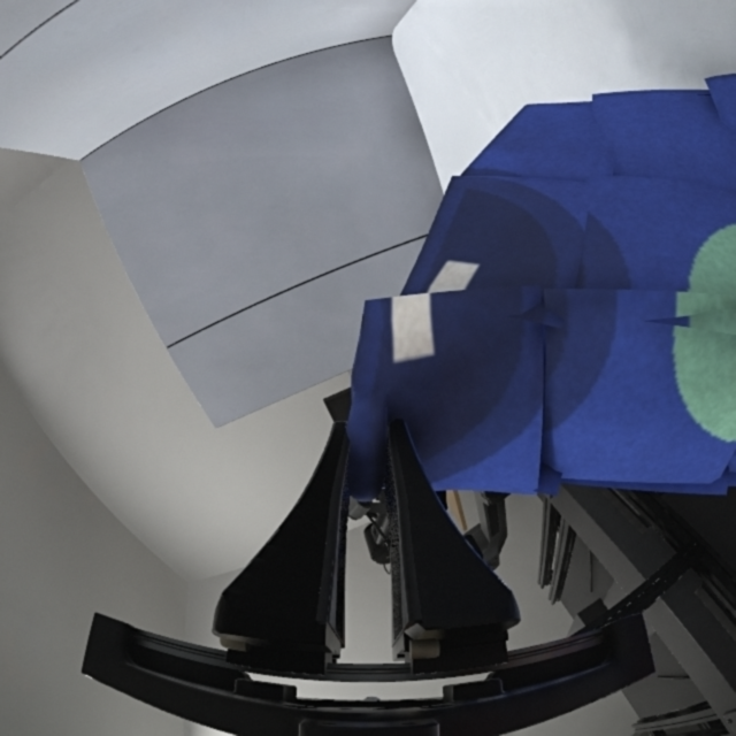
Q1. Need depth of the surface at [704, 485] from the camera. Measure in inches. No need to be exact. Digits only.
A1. 4

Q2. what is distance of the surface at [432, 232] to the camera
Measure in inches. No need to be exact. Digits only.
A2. 5

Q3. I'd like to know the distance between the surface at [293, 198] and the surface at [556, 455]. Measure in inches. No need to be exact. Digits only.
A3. 24

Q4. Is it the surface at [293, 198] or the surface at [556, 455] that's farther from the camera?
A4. surface at [293, 198]

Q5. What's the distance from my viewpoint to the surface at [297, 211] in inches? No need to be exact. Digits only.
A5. 24

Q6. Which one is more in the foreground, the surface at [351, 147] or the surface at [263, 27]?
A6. surface at [263, 27]

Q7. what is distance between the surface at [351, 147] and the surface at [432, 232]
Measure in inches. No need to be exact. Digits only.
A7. 22

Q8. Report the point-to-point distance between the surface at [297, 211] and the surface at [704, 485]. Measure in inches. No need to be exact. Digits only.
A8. 26

